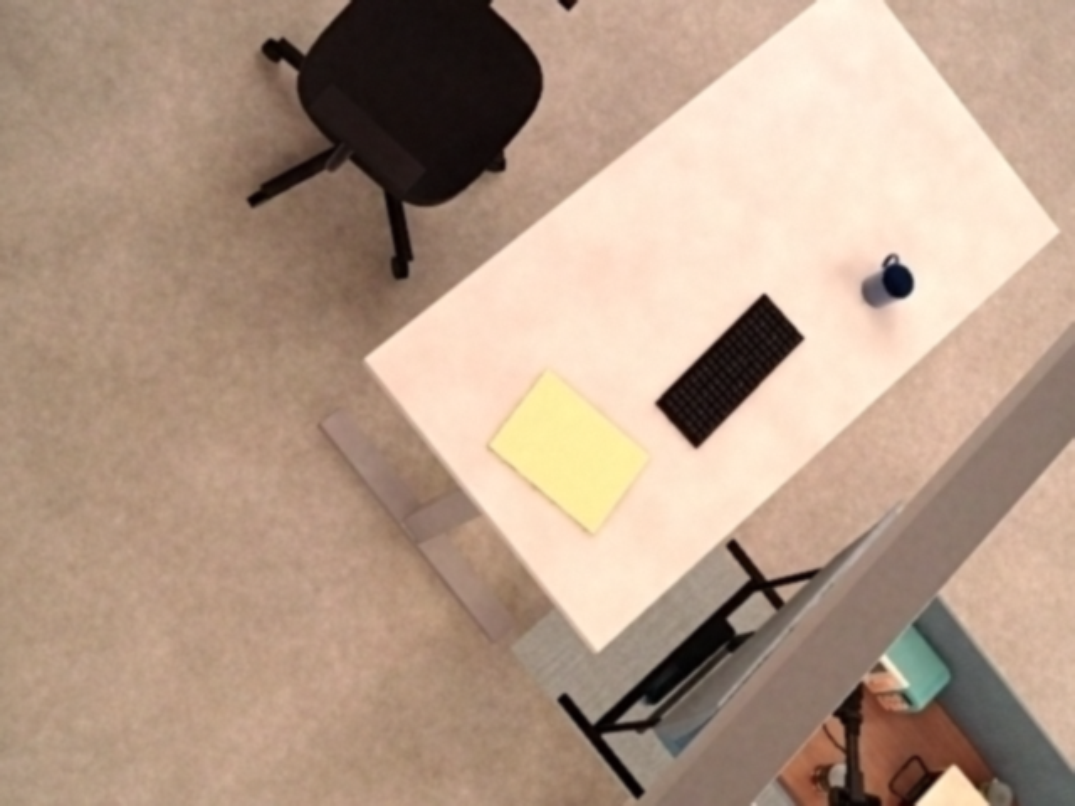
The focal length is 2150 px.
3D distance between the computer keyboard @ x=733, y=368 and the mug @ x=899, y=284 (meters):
0.4
